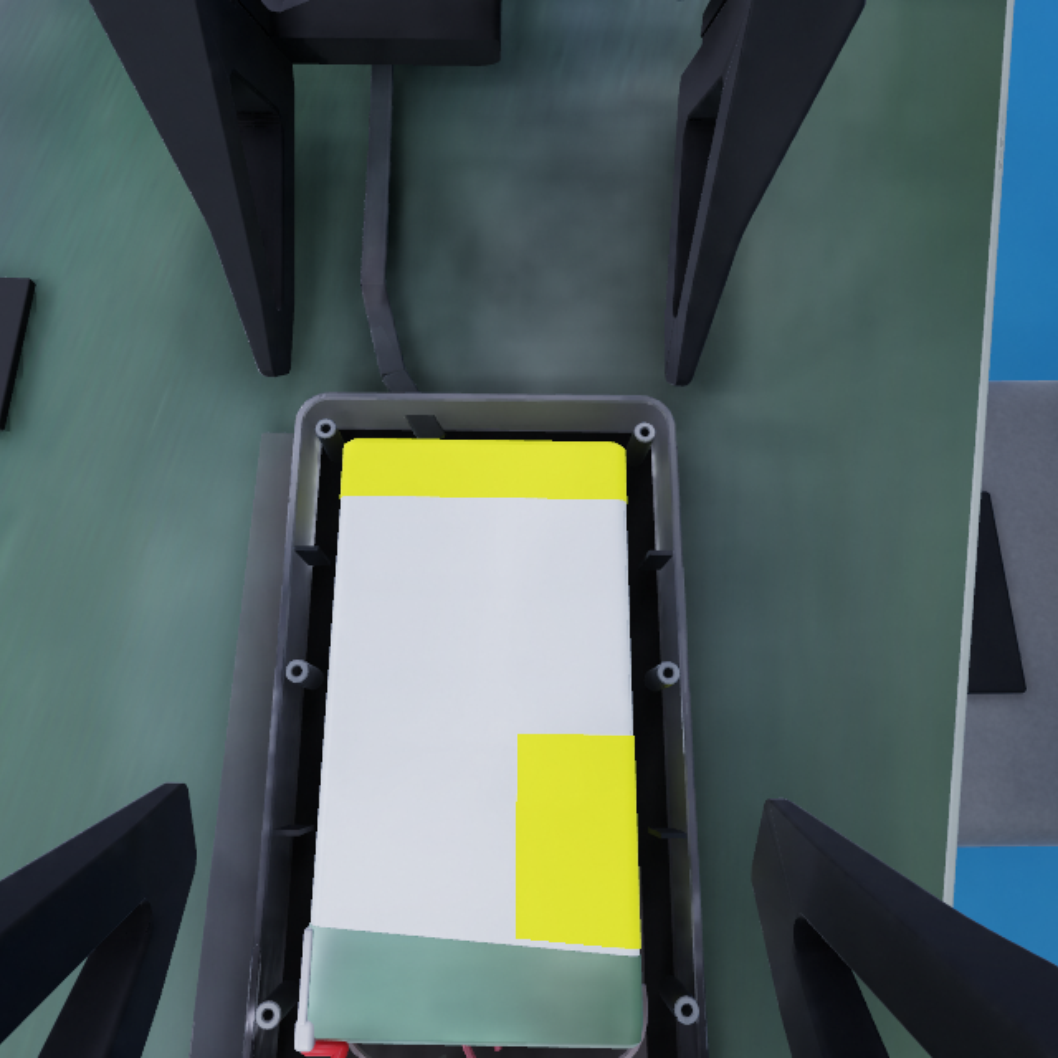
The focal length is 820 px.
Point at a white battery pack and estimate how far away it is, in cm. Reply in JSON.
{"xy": [523, 706], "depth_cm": 14.8}
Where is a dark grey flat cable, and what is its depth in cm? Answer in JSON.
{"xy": [395, 382], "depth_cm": 18.3}
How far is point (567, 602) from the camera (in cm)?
15.3
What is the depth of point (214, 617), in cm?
18.3
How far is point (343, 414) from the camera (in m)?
0.180
